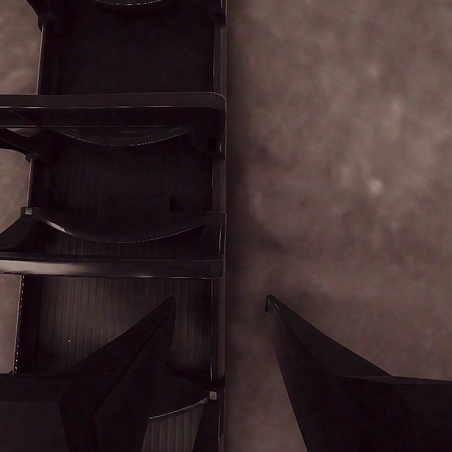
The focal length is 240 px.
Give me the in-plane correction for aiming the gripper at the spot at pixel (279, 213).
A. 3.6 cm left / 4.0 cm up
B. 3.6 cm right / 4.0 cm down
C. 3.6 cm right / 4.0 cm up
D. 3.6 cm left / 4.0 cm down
C.
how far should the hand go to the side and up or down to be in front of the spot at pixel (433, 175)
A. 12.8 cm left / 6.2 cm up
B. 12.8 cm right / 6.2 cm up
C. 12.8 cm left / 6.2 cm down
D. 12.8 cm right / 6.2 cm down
B.
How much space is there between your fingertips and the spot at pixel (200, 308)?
1.4 cm
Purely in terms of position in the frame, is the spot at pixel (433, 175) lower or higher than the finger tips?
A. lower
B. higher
B.
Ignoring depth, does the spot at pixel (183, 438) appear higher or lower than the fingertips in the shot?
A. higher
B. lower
B.
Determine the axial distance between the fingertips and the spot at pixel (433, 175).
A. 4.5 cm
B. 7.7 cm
A.
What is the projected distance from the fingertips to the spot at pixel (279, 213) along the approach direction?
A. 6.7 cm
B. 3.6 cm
B.
